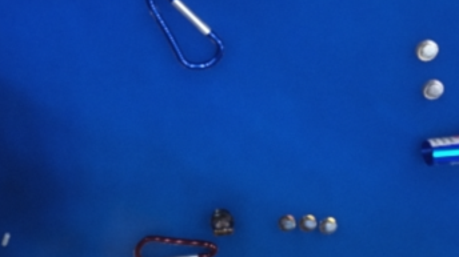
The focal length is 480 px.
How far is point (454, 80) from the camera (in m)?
0.223
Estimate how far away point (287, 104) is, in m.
0.229
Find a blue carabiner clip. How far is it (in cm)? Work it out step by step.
Position in the image: (162, 23)
Endpoints: (167, 41), (194, 13)
Span in pixels = sqrt((194 - 167)^2 + (41 - 13)^2) = 39 px
Real span: about 1.7 cm
Distance = focal length * real span / span in pixels = 480 * 1.7 / 39 = 20.9 cm
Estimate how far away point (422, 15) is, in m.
0.211
